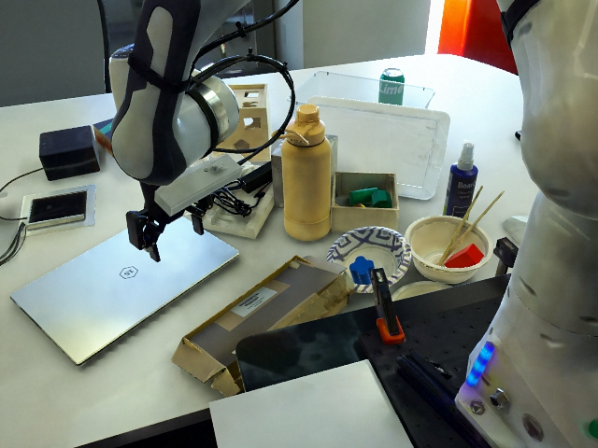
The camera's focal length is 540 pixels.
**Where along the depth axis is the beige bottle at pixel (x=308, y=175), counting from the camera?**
Around 963mm.

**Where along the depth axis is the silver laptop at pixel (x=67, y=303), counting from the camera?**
Around 922mm.

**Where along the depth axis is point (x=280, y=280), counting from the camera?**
Around 930mm.

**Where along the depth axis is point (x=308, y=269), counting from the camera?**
Around 935mm.

